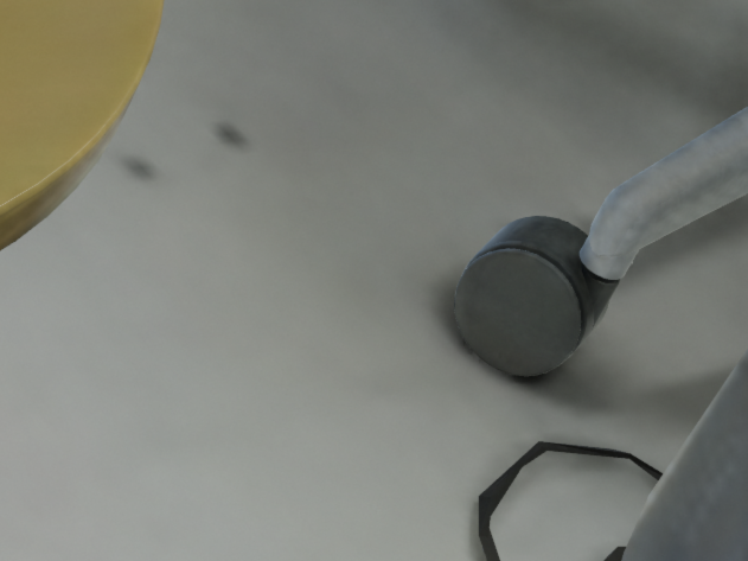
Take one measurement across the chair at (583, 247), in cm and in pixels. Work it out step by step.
True size: about 15.9 cm
Edge pixels: (472, 350), (718, 124)
Apparent size = sqrt((718 - 472)^2 + (350 - 124)^2) = 334 px
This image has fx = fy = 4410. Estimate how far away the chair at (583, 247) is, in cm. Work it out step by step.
Distance from the camera = focal length * true size / apparent size = 4410 * 15.9 / 334 = 209.9 cm
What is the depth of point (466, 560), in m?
1.984
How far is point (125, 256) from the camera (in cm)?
206.6
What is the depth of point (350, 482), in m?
1.995
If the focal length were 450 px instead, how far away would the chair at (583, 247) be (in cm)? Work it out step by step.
Distance from the camera = focal length * true size / apparent size = 450 * 15.9 / 334 = 21.4 cm
